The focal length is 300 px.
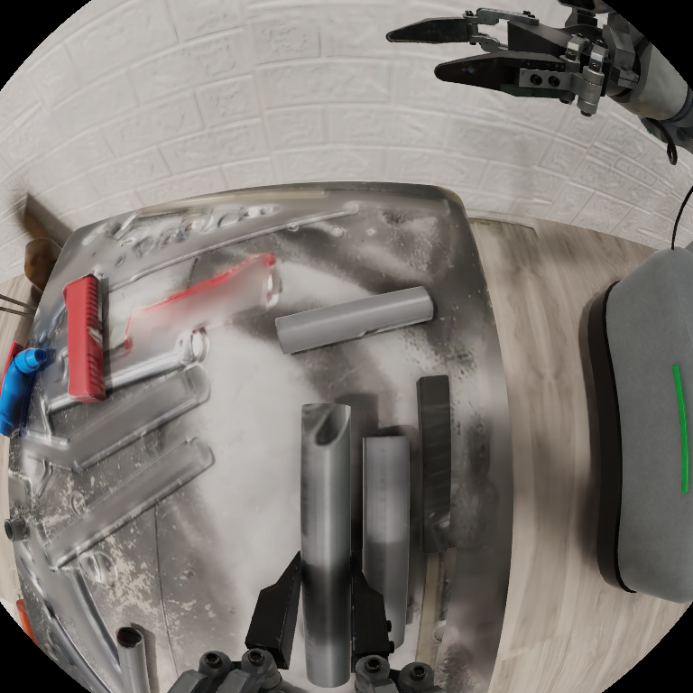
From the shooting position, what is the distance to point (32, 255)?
41.3cm

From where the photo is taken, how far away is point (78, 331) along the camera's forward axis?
0.164m

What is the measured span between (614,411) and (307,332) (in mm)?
457

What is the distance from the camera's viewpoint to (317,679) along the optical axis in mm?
77

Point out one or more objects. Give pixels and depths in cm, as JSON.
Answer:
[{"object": "blue pipe fitting", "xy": [24, 367], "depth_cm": 15.4}, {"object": "short gray pipe", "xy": [352, 325], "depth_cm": 16.5}, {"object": "red angular handle", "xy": [86, 375], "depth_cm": 15.3}]

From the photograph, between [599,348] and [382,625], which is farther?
[599,348]

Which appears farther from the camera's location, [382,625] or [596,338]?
[596,338]

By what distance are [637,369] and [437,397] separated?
0.372 metres

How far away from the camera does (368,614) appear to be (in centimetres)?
7.2

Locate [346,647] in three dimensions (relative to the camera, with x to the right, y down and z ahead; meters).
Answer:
(0.000, 0.141, 0.088)

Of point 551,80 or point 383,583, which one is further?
point 383,583

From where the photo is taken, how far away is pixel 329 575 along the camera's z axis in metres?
0.099

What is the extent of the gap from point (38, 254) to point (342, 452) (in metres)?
0.847

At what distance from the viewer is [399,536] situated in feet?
0.401

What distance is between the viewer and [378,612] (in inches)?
2.89

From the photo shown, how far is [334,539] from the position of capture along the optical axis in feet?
0.347

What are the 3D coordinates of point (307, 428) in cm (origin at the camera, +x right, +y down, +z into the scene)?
(-1.7, 3.5, 12.4)

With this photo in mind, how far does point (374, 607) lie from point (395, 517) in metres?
0.052
